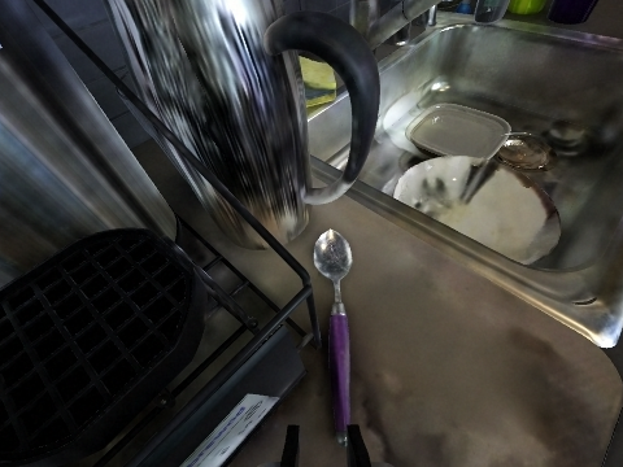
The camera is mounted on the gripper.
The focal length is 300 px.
Depth comparison of the translucent lid at (456, 134) and the point at (107, 217): the farther is the translucent lid at (456, 134).
The point at (270, 415) appears at a camera distance of 0.206 meters.
The depth of the point at (3, 455) is 0.115 meters.
From the camera's viewpoint, the closer of the point at (157, 367) and the point at (458, 92) is the point at (157, 367).
The point at (121, 109) has a depth from the camera of 0.401 meters.
Going straight from the point at (107, 217) to the translucent lid at (456, 134) covers 0.557 meters.
